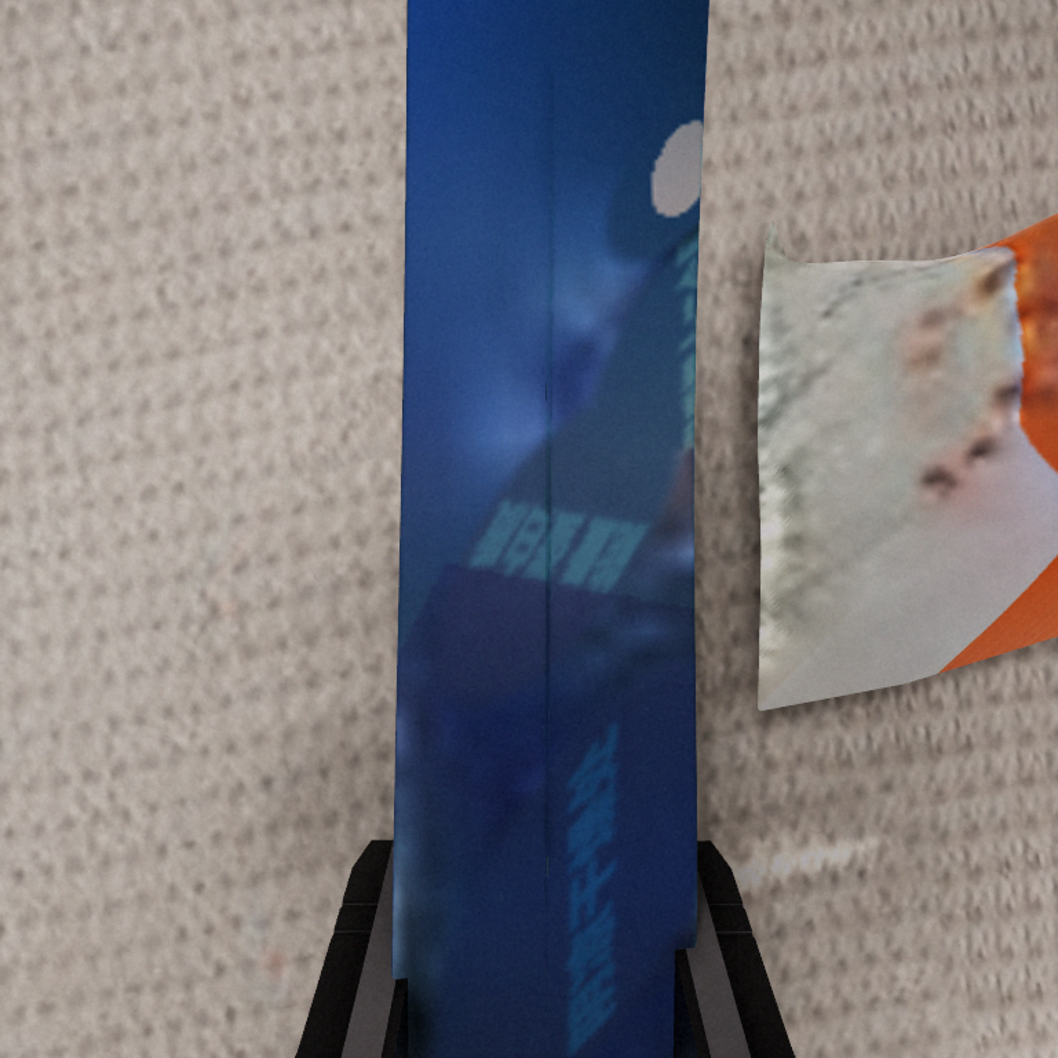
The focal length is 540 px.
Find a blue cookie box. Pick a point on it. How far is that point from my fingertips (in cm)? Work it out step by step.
Where the fingertips would meet: at (540, 863), depth ≈ 10.0 cm
Blue cookie box: at (517, 951), depth ≈ 7.7 cm
Ahead = object depth − fingertip depth = 7.7 − 10.0 = -2.3 cm
Right of the fingertips ≈ -0.4 cm
Down from the fingertips ≈ -0.2 cm
Straight-line distance = √(ahead² + right² + down²) = √((-2.3)² + (-0.4)² + (-0.2)²) = 2.3 cm
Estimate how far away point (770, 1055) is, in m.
0.071
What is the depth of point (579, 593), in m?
0.074
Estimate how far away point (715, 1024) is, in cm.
7.1
